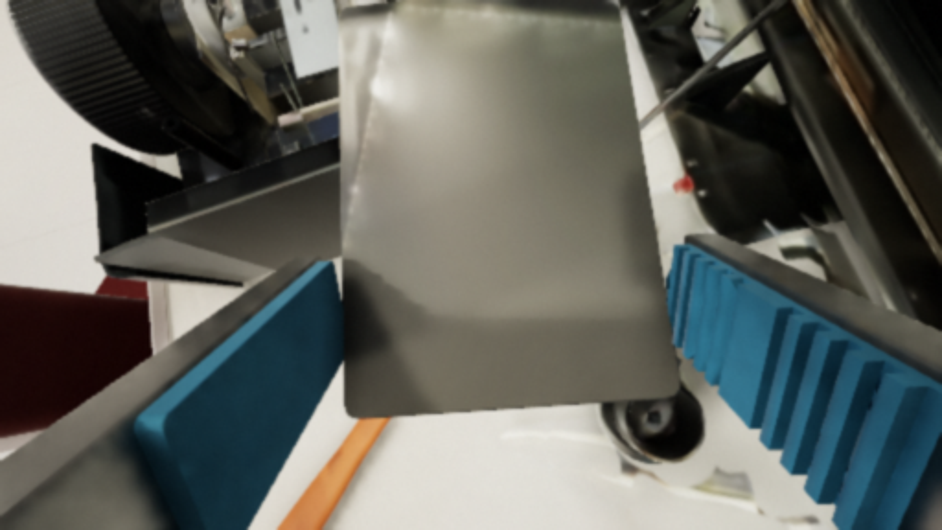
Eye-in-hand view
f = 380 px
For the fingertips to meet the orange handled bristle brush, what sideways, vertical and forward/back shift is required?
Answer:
left: 75 millimetres / down: 132 millimetres / forward: 78 millimetres
